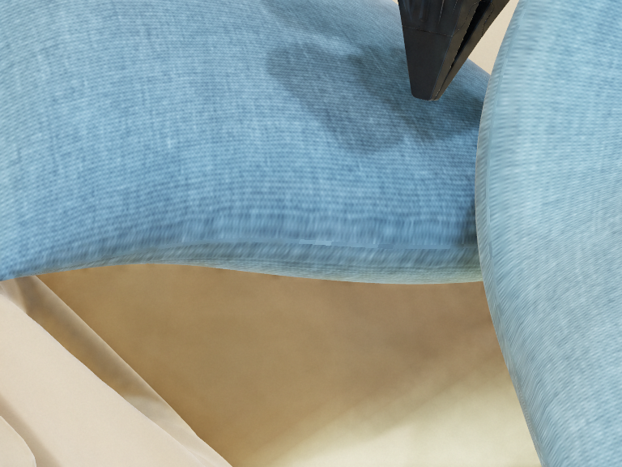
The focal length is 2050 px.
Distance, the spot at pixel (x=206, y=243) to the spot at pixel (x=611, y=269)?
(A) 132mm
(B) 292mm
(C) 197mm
(C)
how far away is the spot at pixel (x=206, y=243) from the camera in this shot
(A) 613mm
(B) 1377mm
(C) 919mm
(C)
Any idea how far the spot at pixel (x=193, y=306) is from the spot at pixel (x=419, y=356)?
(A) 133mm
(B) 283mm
(A)
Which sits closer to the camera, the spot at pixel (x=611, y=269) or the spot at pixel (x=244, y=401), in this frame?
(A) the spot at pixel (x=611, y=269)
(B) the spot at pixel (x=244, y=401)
(A)
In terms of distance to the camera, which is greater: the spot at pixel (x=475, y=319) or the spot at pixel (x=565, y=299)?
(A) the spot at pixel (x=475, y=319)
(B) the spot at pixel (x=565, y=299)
(A)
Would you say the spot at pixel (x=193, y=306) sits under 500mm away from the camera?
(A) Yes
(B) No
(B)
